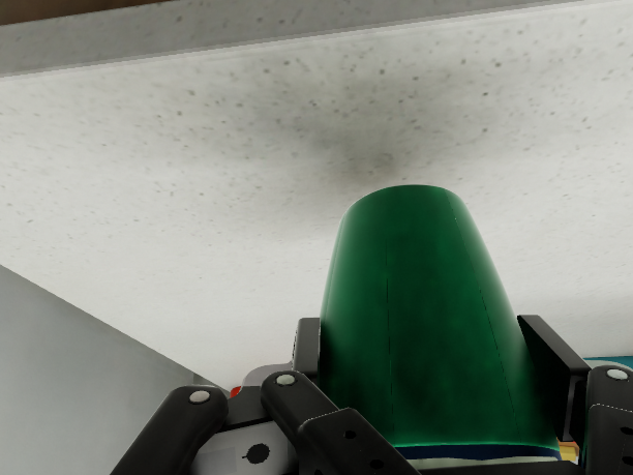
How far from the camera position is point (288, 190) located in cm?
24.0

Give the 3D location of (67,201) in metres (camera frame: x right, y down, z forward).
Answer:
(-0.120, -0.018, 0.249)

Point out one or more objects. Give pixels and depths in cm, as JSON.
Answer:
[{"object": "green cup", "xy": [409, 251], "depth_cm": 14.6}]

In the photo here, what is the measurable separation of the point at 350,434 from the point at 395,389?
0.034 meters

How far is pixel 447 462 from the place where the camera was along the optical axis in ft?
0.311

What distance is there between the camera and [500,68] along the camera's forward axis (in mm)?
170

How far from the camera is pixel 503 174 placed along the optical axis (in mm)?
227

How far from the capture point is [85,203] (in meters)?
0.251

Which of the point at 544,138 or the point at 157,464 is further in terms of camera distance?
the point at 544,138

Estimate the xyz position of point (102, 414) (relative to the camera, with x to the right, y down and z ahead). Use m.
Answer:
(-0.214, 0.178, 0.519)

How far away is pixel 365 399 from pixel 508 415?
0.112 feet

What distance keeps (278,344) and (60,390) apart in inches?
7.75

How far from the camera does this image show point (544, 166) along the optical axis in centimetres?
22.1

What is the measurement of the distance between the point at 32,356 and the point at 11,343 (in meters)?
0.026

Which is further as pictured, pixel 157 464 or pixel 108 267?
pixel 108 267

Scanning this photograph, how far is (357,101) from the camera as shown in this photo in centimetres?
18.5

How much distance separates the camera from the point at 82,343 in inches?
19.54

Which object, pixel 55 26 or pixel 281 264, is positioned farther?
pixel 281 264
